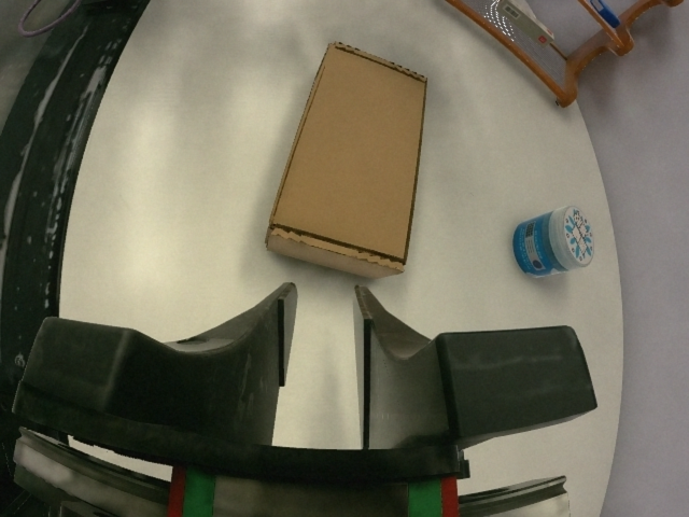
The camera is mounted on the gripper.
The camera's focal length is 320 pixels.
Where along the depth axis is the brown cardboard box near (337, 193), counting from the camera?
About 21.1 centimeters.
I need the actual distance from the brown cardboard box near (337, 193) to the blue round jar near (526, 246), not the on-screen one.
About 21.0 centimeters.
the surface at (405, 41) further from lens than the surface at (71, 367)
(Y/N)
Y.
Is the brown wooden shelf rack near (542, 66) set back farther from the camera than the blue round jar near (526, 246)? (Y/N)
Y.
